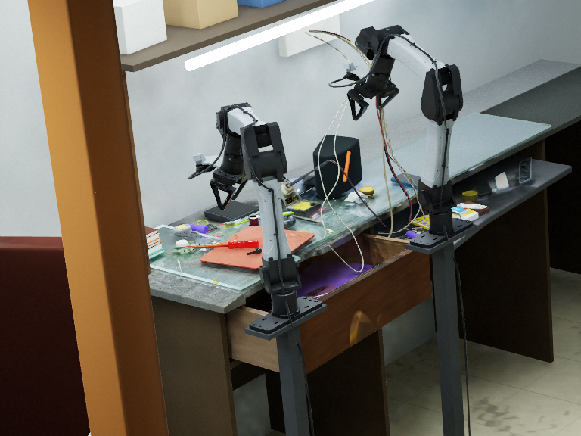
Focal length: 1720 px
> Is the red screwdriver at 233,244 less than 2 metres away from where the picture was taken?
No
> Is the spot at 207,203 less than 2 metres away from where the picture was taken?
No
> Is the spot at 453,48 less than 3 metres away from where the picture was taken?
No
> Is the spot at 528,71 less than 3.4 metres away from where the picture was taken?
No
